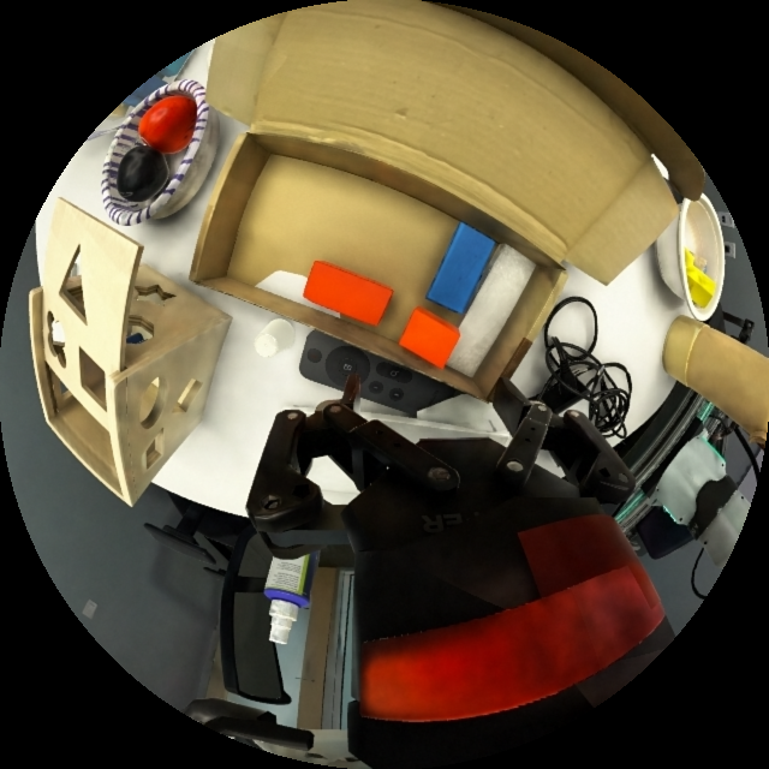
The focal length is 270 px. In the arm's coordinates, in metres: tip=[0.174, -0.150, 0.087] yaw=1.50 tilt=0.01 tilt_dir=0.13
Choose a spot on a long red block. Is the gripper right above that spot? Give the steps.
Long red block: at (370, 299)
Where the gripper would land: (418, 357)
Gap right in the image ≈ -0.039 m
Gap up in the image ≈ 0.048 m
Image right, in the arm's axes = (cos(yaw), sin(yaw)) = (cos(1.50), sin(1.50)) = (0.071, 0.997)
Image up, in the arm's axes = (-sin(yaw), cos(yaw)) = (-0.997, 0.071)
Move = gap right · image right + gap up · image up = -0.039 · (0.071, 0.997) + 0.048 · (-0.997, 0.071) = (-0.051, -0.035) m
Target = tip + move = (0.174, -0.150) + (-0.051, -0.035) = (0.123, -0.185) m
Distance to move = √((-0.051)² + (-0.035)²) = 0.062 m
Lined up (within 0.02 m)? 0.062 ≥ 0.02, so no
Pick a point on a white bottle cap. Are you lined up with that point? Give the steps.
White bottle cap: at (273, 341)
Where the gripper would land: (418, 357)
Gap right in the image ≈ -0.114 m
Gap up in the image ≈ 0.018 m
Image right, in the arm's axes = (cos(yaw), sin(yaw)) = (cos(1.50), sin(1.50)) = (0.071, 0.997)
Image up, in the arm's axes = (-sin(yaw), cos(yaw)) = (-0.997, 0.071)
Move = gap right · image right + gap up · image up = -0.114 · (0.071, 0.997) + 0.018 · (-0.997, 0.071) = (-0.026, -0.112) m
Target = tip + move = (0.174, -0.150) + (-0.026, -0.112) = (0.148, -0.262) m
Distance to move = √((-0.026)² + (-0.112)²) = 0.115 m
Lined up (within 0.02 m)? 0.115 ≥ 0.02, so no
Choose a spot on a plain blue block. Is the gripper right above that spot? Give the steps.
Plain blue block: at (468, 257)
Where the gripper would land: (418, 357)
Gap right in the image ≈ 0.028 m
Gap up in the image ≈ 0.082 m
Image right, in the arm's axes = (cos(yaw), sin(yaw)) = (cos(1.50), sin(1.50)) = (0.071, 0.997)
Image up, in the arm's axes = (-sin(yaw), cos(yaw)) = (-0.997, 0.071)
Move = gap right · image right + gap up · image up = 0.028 · (0.071, 0.997) + 0.082 · (-0.997, 0.071) = (-0.080, 0.034) m
Target = tip + move = (0.174, -0.150) + (-0.080, 0.034) = (0.094, -0.116) m
Distance to move = √((-0.080)² + 0.034²) = 0.087 m
Lined up (within 0.02 m)? 0.087 ≥ 0.02, so no
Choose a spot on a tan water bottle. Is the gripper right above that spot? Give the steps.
Tan water bottle: at (679, 344)
Where the gripper would land: (418, 357)
Gap right in the image ≈ 0.357 m
Gap up in the image ≈ 0.045 m
Image right, in the arm's axes = (cos(yaw), sin(yaw)) = (cos(1.50), sin(1.50)) = (0.071, 0.997)
Image up, in the arm's axes = (-sin(yaw), cos(yaw)) = (-0.997, 0.071)
Move = gap right · image right + gap up · image up = 0.357 · (0.071, 0.997) + 0.045 · (-0.997, 0.071) = (-0.020, 0.359) m
Target = tip + move = (0.174, -0.150) + (-0.020, 0.359) = (0.154, 0.209) m
Distance to move = √((-0.020)² + 0.359²) = 0.360 m
Lined up (within 0.02 m)? 0.360 ≥ 0.02, so no
